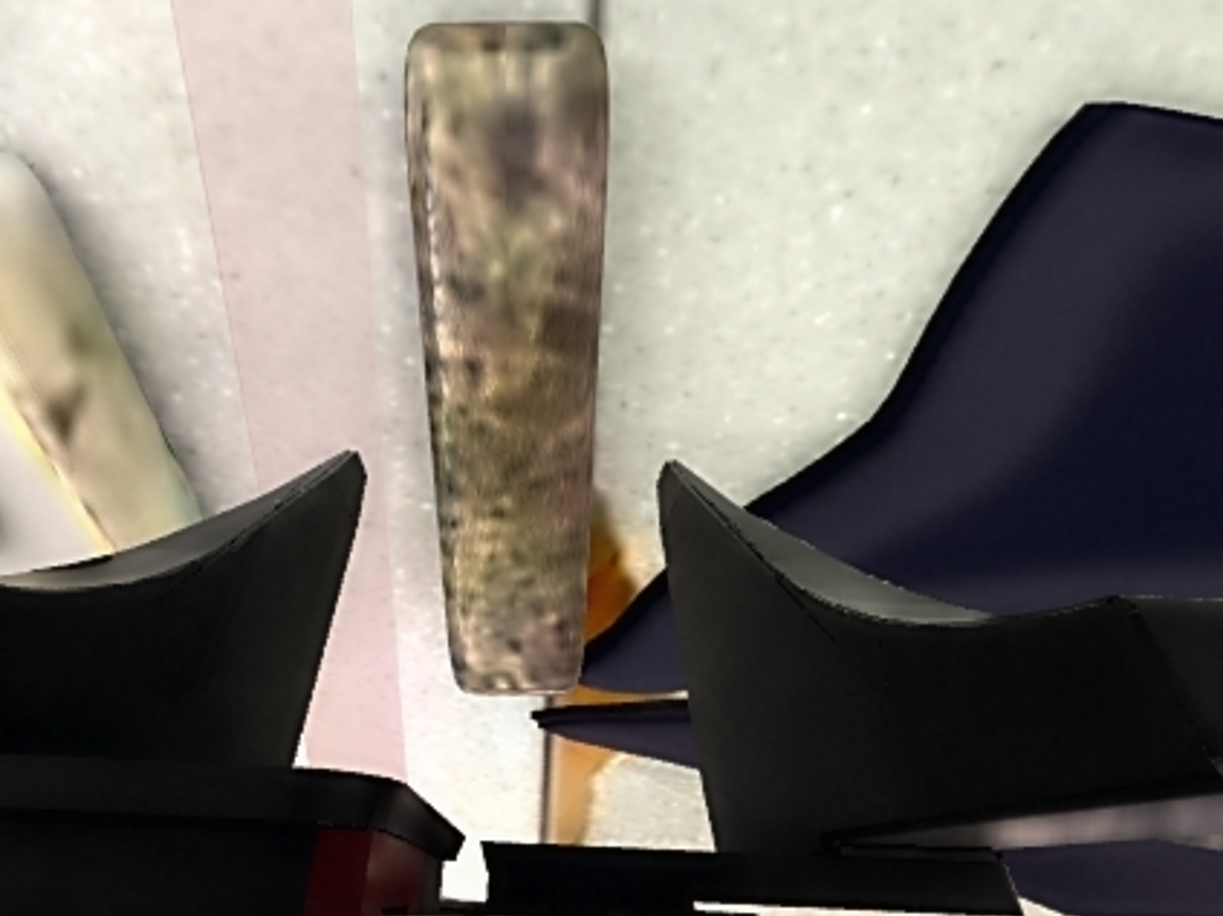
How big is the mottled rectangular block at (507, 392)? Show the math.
Actual span ≈ 21.2 cm
Edges: (507, 20), (507, 695)
Span in pixels = 695 - 20 = 675 px
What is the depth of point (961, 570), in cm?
24.2
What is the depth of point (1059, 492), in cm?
22.5
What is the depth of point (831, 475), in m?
0.227
